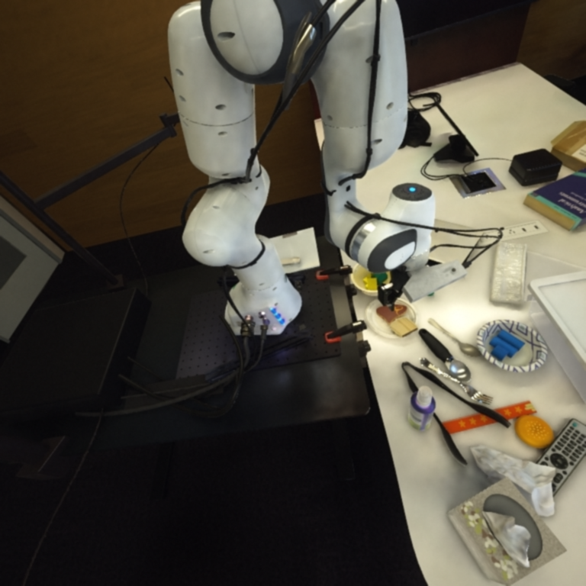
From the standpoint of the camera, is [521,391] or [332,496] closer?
[521,391]

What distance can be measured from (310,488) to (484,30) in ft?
8.420

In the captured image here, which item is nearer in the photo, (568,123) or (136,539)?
(568,123)

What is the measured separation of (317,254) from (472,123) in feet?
3.951

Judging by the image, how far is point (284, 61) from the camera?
0.945 ft

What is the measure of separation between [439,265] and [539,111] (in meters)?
1.418

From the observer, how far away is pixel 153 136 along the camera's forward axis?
0.951 m

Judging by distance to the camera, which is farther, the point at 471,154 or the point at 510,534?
the point at 471,154

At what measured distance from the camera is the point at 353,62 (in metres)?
0.317

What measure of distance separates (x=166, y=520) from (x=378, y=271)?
62.95 inches

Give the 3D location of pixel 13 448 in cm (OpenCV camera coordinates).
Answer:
(-65.2, 36.2, 70.4)

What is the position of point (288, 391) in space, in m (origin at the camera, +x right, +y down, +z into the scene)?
(-0.010, 0.240, 0.734)

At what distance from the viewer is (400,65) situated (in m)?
0.333

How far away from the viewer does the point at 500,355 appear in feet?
2.557

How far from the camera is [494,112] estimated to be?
4.979ft

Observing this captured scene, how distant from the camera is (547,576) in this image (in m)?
0.552

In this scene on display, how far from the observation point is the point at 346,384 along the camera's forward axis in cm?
71.1
